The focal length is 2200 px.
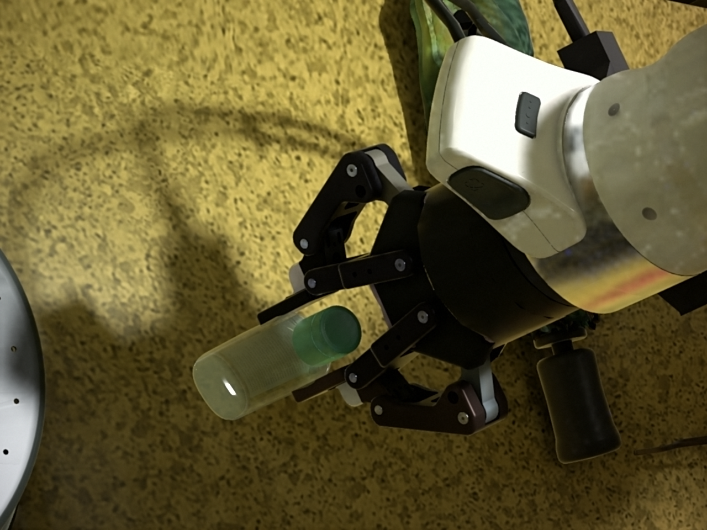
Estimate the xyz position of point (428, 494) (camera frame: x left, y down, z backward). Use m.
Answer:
(-0.040, 0.123, -1.172)

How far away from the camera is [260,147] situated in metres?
1.181

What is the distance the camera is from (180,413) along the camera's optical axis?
110.5cm

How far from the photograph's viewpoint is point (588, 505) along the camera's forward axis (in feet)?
4.033

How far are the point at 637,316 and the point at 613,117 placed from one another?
1.467 feet

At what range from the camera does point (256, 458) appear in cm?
112.1

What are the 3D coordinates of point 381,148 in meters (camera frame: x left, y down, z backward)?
(-0.012, -0.052, -0.983)

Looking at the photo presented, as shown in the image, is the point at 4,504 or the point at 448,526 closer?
the point at 4,504

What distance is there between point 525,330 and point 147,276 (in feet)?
0.836

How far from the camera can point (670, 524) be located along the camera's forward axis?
1258mm

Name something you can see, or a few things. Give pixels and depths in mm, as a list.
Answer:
- green folded umbrella (575, 395): 1205 mm

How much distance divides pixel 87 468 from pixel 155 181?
0.528 ft

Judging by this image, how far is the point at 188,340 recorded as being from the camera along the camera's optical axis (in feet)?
3.674

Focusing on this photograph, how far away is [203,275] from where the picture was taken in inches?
44.75

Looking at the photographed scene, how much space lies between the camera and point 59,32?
1133 mm

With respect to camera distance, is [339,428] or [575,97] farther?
[339,428]
